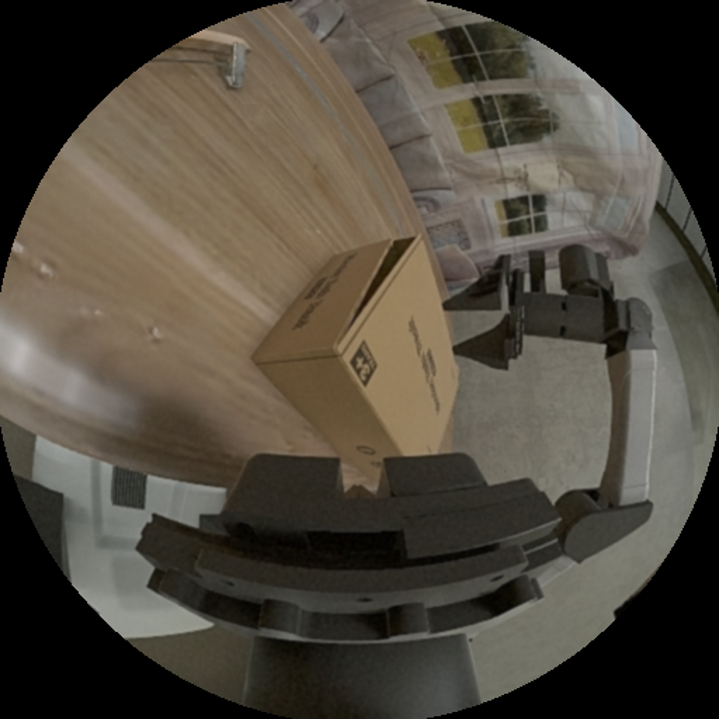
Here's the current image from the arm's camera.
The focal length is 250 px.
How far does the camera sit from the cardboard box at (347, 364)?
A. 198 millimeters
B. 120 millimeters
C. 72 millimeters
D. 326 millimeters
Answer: B
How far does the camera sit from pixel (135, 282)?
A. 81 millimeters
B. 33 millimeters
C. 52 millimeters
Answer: A
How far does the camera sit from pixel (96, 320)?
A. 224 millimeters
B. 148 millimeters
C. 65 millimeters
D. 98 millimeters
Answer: C
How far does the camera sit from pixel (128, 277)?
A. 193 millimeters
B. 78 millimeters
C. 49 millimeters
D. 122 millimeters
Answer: B
